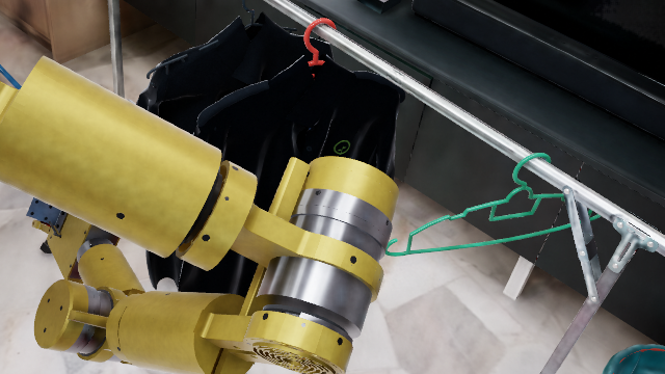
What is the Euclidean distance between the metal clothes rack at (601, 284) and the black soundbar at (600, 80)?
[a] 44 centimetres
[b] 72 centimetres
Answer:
[b] 72 centimetres
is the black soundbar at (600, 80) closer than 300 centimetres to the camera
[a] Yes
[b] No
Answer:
[a] Yes
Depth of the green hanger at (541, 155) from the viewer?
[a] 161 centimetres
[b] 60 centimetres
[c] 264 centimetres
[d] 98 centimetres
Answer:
[d] 98 centimetres
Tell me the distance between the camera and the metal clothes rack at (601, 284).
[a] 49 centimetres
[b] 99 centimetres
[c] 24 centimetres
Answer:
[b] 99 centimetres
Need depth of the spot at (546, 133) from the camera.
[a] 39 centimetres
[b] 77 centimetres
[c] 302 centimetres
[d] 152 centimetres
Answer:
[d] 152 centimetres
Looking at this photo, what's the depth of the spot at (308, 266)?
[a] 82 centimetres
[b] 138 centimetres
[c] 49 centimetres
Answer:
[c] 49 centimetres
